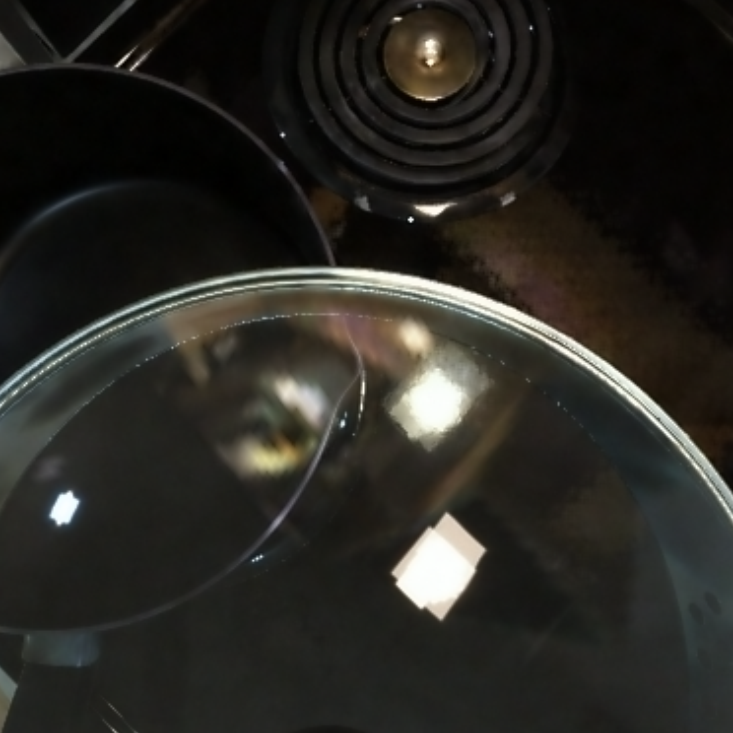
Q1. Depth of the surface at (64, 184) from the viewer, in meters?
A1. 0.247 meters

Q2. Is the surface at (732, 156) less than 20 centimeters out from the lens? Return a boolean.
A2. False

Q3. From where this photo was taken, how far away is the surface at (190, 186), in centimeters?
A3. 26.0 centimeters

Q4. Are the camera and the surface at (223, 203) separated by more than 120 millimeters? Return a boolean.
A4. True

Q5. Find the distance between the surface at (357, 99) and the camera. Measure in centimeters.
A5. 28.2 centimeters

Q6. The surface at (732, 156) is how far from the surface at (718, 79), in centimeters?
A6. 4.7 centimeters

